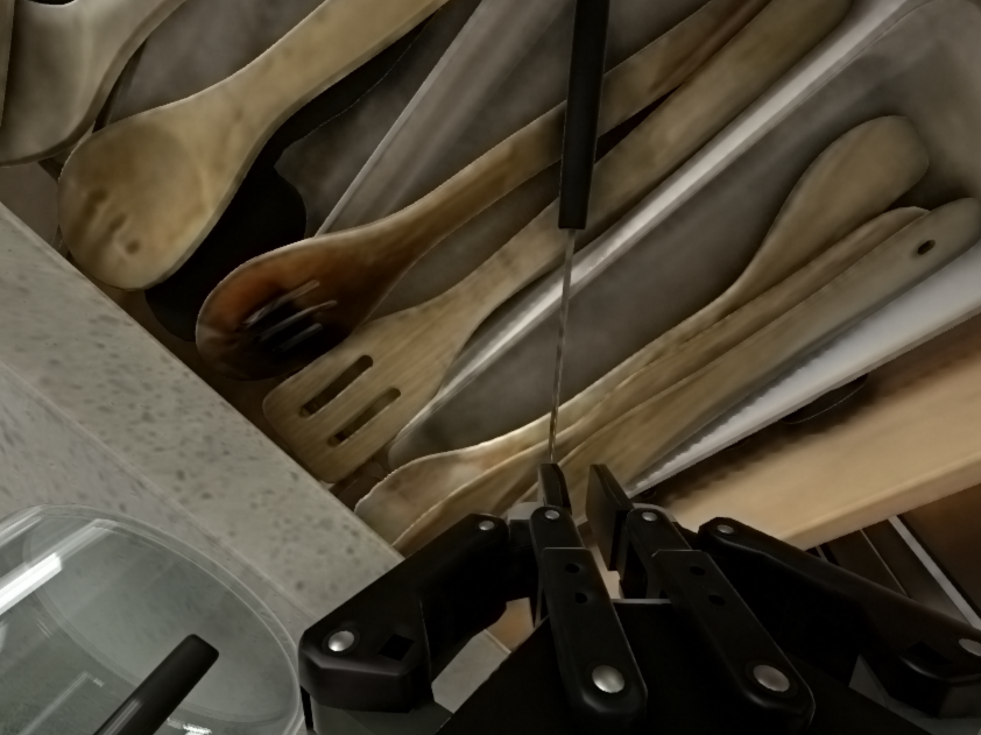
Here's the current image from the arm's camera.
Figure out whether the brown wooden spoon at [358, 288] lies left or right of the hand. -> left
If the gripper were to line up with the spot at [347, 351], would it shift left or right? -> left
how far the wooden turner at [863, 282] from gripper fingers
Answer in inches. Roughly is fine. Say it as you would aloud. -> six inches
